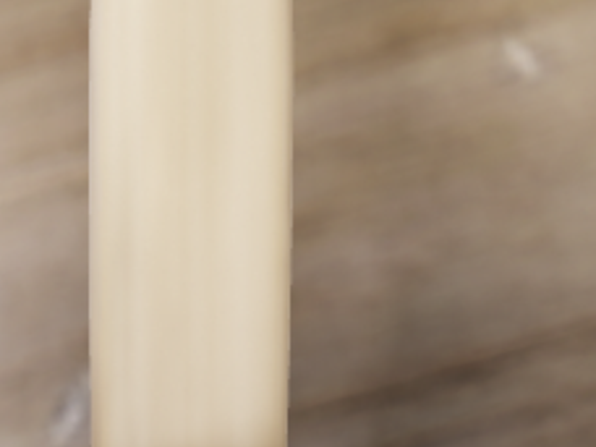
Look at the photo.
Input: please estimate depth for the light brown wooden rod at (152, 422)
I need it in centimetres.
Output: 9.9 cm.
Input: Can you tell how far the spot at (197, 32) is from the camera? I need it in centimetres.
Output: 10.0 cm.
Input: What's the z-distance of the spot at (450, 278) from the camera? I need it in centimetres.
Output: 17.0 cm.
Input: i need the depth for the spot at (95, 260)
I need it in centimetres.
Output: 10.0 cm.
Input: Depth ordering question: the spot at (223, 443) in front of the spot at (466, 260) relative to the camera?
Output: Yes.
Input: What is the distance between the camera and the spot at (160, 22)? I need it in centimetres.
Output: 10.0 cm.
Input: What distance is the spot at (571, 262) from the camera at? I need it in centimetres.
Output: 17.1 cm.
